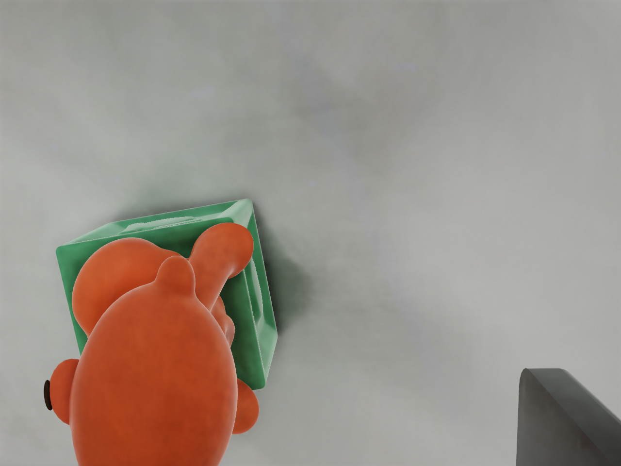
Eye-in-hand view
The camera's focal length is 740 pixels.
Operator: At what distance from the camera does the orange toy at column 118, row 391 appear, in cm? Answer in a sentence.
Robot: In this image, the depth of the orange toy at column 118, row 391 is roughly 14.7 centimeters.
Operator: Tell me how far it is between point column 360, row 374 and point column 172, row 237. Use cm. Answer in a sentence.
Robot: Measured point to point, point column 360, row 374 and point column 172, row 237 are 10.1 centimeters apart.
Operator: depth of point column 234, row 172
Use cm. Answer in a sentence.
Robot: Point column 234, row 172 is at a depth of 27.0 centimeters.
